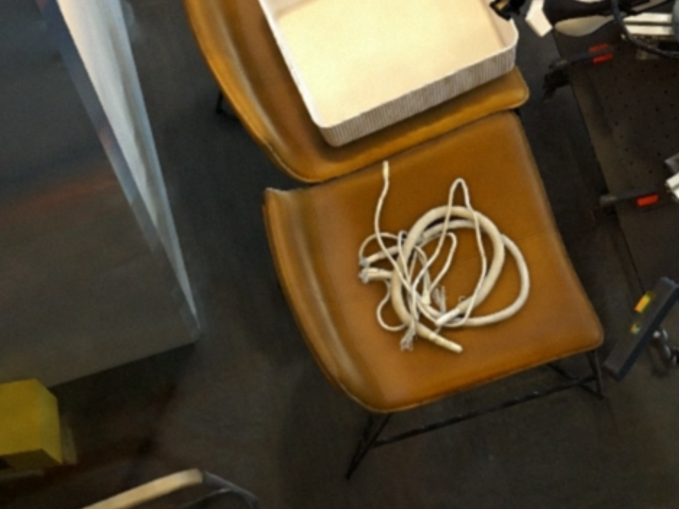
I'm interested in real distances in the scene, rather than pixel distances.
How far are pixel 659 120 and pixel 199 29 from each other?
0.831 m

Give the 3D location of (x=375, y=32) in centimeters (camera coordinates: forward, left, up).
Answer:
(442.7, -6.4, 39.6)

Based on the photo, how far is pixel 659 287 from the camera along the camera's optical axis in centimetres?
387.6

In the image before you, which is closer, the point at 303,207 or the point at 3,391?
the point at 303,207

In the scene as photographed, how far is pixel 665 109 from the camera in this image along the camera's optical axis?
4.363 meters

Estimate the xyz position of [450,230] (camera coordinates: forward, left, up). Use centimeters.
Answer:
(437.1, -19.6, 4.2)

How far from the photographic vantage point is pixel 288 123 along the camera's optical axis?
172.62 inches

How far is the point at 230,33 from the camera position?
14.317ft

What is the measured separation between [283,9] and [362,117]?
0.302 metres

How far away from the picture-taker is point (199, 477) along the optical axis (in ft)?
14.376

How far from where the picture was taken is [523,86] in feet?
14.416

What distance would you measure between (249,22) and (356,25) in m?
0.191

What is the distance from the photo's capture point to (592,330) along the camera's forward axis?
4.300 metres

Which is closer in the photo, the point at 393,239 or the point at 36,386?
the point at 393,239

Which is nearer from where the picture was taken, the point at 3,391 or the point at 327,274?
the point at 327,274

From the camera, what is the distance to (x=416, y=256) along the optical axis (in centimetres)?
436.0

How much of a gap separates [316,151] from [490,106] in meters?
0.316
